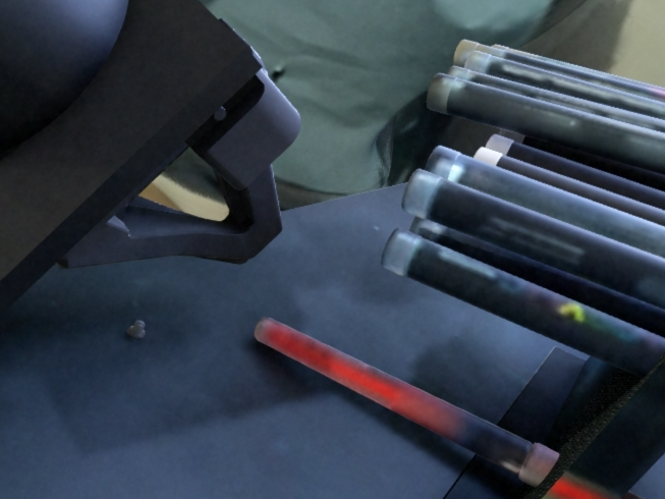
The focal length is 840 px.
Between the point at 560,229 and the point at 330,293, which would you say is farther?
the point at 330,293

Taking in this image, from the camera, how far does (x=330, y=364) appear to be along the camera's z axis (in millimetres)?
247

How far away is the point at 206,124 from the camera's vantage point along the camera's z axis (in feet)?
0.522

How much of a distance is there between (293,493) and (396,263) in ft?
0.220

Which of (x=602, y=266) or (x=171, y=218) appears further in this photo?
(x=171, y=218)

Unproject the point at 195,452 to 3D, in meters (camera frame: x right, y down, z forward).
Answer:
(-0.035, 0.052, 0.215)

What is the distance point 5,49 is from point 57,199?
0.089 feet

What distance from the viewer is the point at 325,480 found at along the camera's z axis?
22.7 centimetres

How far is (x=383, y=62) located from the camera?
0.637 meters

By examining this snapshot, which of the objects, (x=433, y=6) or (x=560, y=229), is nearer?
(x=560, y=229)

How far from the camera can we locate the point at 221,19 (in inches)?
7.81

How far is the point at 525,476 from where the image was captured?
0.743ft

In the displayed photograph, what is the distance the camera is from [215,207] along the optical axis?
886 mm

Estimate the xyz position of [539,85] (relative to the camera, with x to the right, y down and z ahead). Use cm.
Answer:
(6.5, -5.2, 26.5)

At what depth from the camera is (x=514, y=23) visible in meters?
0.579

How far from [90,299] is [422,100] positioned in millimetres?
510

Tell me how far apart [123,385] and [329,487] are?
0.061 meters
